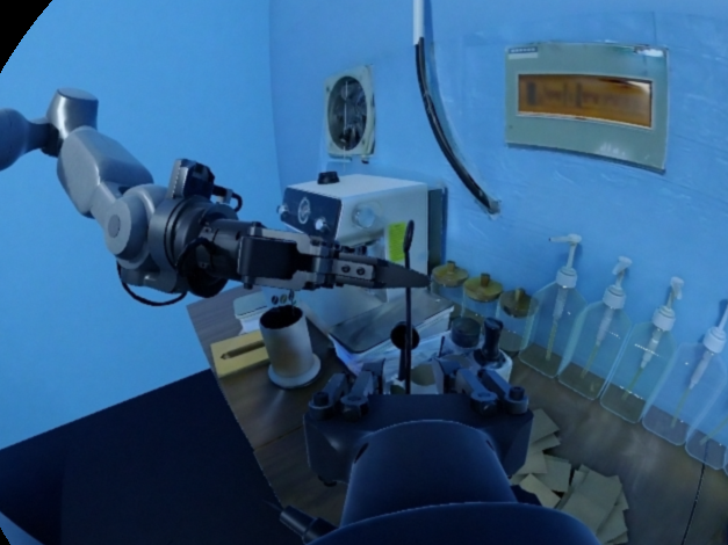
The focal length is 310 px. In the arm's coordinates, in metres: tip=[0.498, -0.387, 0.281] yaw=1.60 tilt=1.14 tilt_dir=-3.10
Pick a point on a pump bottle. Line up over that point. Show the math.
Pump bottle: pixel (539, 338)
Spot straight below the gripper: (408, 504)
Error right in the picture ≈ 0.261 m
Error up in the picture ≈ 0.267 m
Picture right, in the arm's axes = (cos(yaw), sin(yaw)) = (cos(1.60), sin(1.60)) = (-0.029, 1.000)
Picture up, in the arm's axes = (-sin(yaw), cos(yaw)) = (-1.000, -0.029)
Move = error right × picture right + error up × picture up = 0.261 × (-0.029, 1.000) + 0.267 × (-1.000, -0.029) = (-0.275, 0.253) m
Target = tip + move = (0.498, -0.387) + (-0.275, 0.253) = (0.223, -0.134) m
Length of the move = √((-0.275)² + 0.253²) = 0.374 m
Lined up already (within 0.02 m)? 0.374 ≥ 0.02, so no
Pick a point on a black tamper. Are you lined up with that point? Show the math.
Black tamper: pixel (491, 327)
Spot straight below the gripper: (408, 504)
Error right in the picture ≈ 0.145 m
Error up in the picture ≈ 0.232 m
Picture right, in the arm's axes = (cos(yaw), sin(yaw)) = (cos(1.60), sin(1.60)) = (-0.029, 1.000)
Picture up, in the arm's axes = (-sin(yaw), cos(yaw)) = (-1.000, -0.029)
Move = error right × picture right + error up × picture up = 0.145 × (-0.029, 1.000) + 0.232 × (-1.000, -0.029) = (-0.236, 0.138) m
Target = tip + move = (0.498, -0.387) + (-0.236, 0.138) = (0.262, -0.249) m
Length of the move = √((-0.236)² + 0.138²) = 0.273 m
Lined up (within 0.02 m)? 0.273 ≥ 0.02, so no
